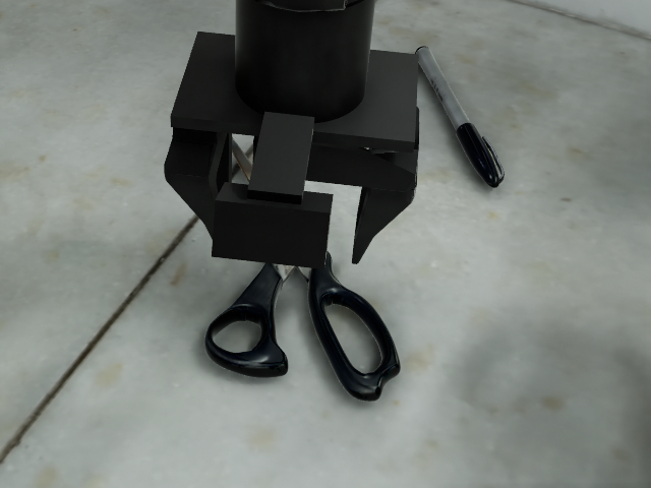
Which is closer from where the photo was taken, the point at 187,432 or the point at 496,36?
the point at 187,432

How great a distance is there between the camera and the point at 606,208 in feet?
1.924

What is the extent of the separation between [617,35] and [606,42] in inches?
0.56

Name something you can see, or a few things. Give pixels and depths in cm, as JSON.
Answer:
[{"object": "black-handled scissors", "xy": [321, 292], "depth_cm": 50.8}, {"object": "grey marker", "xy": [445, 98], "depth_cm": 63.7}]

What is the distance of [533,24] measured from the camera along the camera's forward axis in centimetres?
72.8

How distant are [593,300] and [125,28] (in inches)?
13.90

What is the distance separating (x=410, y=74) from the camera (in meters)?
0.466

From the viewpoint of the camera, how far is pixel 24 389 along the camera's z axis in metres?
0.465

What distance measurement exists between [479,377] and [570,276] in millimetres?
91

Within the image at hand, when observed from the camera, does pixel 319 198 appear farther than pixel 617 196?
No

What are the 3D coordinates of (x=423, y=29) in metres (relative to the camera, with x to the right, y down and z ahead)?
(0.067, -0.146, 0.712)

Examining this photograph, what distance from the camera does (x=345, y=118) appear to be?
44.0cm

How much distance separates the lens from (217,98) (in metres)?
0.444

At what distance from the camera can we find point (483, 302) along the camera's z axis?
52.5 centimetres

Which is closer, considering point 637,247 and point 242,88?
point 242,88

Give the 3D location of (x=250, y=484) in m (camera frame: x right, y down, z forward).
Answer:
(-0.031, 0.101, 0.437)

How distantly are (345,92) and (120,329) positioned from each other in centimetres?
16.1

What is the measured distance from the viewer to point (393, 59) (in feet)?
1.554
